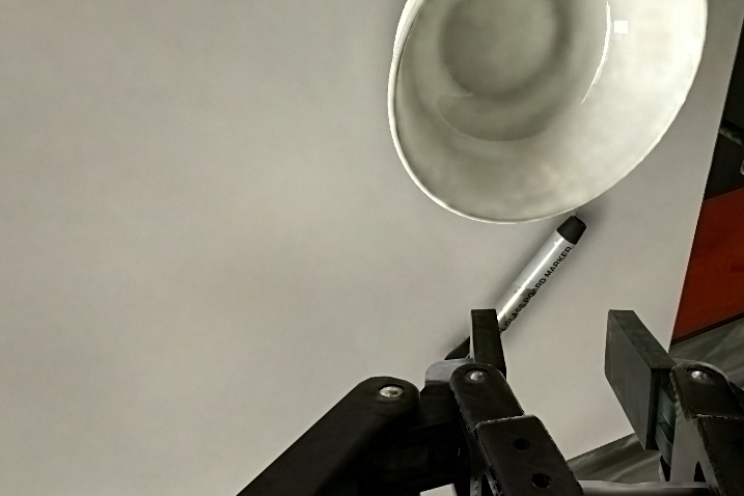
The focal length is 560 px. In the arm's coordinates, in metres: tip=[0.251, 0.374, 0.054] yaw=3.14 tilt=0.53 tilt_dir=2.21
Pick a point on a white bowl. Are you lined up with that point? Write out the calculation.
White bowl: pixel (585, 73)
Spot straight below the gripper: (458, 191)
Gap right in the image ≈ 0.073 m
Gap up in the image ≈ 0.028 m
Image right, in the arm's axes = (cos(yaw), sin(yaw)) = (cos(3.14), sin(3.14)) = (-1.000, 0.002)
Image up, in the arm's axes = (-sin(yaw), cos(yaw)) = (-0.002, -1.000)
Move = gap right · image right + gap up · image up = 0.073 · (-1.000, 0.002) + 0.028 · (-0.002, -1.000) = (-0.073, -0.028) m
Goal = tip + move = (0.251, 0.374) + (-0.073, -0.028) = (0.178, 0.346) m
Distance to move = √((-0.073)² + (-0.028)²) = 0.078 m
Lined up (within 0.02 m)? 0.078 ≥ 0.02, so no
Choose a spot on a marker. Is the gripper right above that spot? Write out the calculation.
Marker: pixel (533, 274)
Spot straight below the gripper: (458, 191)
Gap right in the image ≈ 0.065 m
Gap up in the image ≈ -0.104 m
Image right, in the arm's axes = (cos(yaw), sin(yaw)) = (cos(3.14), sin(3.14)) = (-1.000, 0.002)
Image up, in the arm's axes = (-sin(yaw), cos(yaw)) = (-0.002, -1.000)
Move = gap right · image right + gap up · image up = 0.065 · (-1.000, 0.002) + (-0.104) · (-0.002, -1.000) = (-0.065, 0.104) m
Goal = tip + move = (0.251, 0.374) + (-0.065, 0.104) = (0.186, 0.478) m
Distance to move = √((-0.065)² + 0.104²) = 0.123 m
Lined up (within 0.02 m)? 0.123 ≥ 0.02, so no
